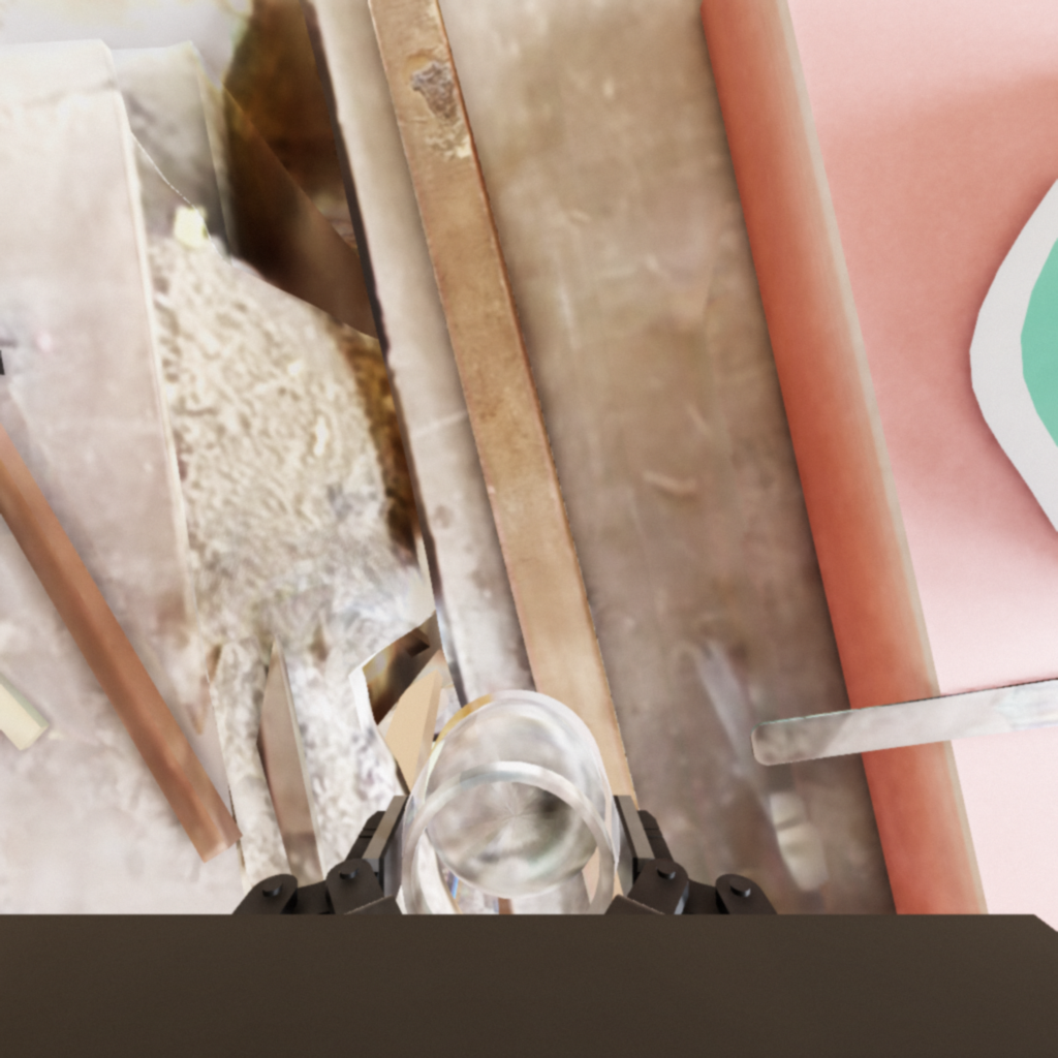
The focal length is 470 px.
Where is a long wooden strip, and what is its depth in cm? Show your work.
Location: (492, 376)
Opposite edges: (468, 413), (538, 396)
Size in pixels = sqrt((538 - 468)^2 + (413 - 396)^2) = 72 px
Physical size: about 4.4 cm
Distance from the camera = focal length * physical size / size in pixels = 470 * 4.4 / 72 = 28.7 cm
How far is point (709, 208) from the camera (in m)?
0.293
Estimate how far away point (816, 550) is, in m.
0.296
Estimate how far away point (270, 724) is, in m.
0.315
